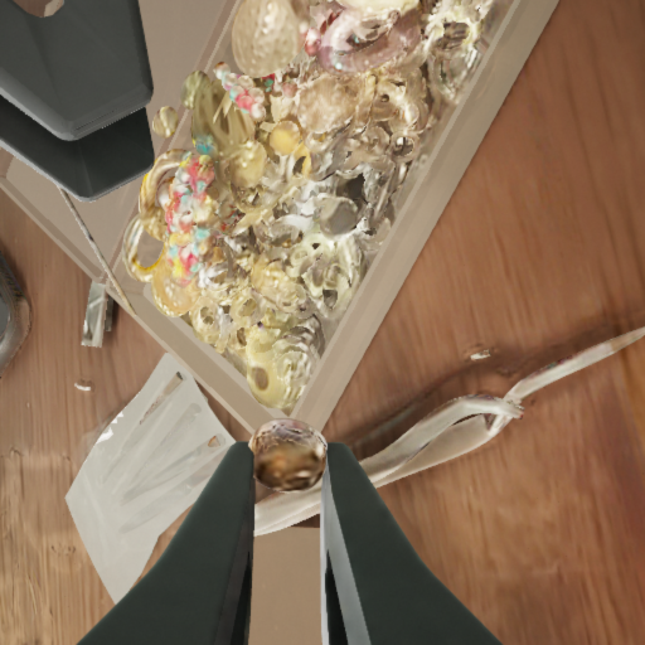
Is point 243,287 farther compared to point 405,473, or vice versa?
point 243,287

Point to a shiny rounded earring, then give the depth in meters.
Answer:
[294, 447], 0.099 meters

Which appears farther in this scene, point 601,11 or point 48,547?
point 48,547

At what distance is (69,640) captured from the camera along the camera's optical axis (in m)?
0.257

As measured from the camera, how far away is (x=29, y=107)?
9.9cm

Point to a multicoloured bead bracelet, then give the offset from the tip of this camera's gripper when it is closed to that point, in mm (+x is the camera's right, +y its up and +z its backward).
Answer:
[202, 251], offset (-28, 42, -91)

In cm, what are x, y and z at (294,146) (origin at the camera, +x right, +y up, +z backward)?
(-0.8, 4.8, -20.1)

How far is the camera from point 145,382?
0.251 m

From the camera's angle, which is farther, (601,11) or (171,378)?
(171,378)

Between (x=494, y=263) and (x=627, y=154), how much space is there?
39mm

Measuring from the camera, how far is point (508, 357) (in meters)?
0.180

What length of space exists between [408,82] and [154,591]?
0.155m

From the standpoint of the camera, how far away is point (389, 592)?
69 millimetres

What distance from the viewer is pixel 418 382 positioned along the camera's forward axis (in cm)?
19.3

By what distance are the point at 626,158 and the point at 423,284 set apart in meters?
0.057

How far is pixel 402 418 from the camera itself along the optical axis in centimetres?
19.4

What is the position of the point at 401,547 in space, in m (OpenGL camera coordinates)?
(0.008, -0.024, -0.077)

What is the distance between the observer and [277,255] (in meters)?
0.203

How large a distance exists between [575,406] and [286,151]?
0.100 meters
